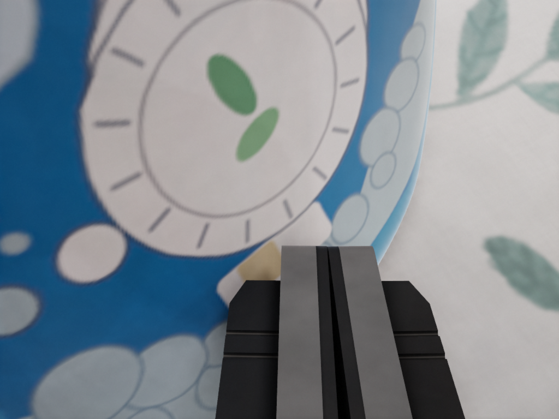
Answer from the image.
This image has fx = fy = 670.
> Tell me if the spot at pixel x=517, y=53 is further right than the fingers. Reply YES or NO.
YES
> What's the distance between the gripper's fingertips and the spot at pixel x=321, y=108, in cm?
Roughly 3 cm
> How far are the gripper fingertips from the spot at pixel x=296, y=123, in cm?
Roughly 3 cm
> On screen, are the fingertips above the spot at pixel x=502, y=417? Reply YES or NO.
YES
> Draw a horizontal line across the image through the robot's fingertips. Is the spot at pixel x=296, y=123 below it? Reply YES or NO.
NO
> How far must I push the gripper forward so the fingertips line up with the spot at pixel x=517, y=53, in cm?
Roughly 12 cm
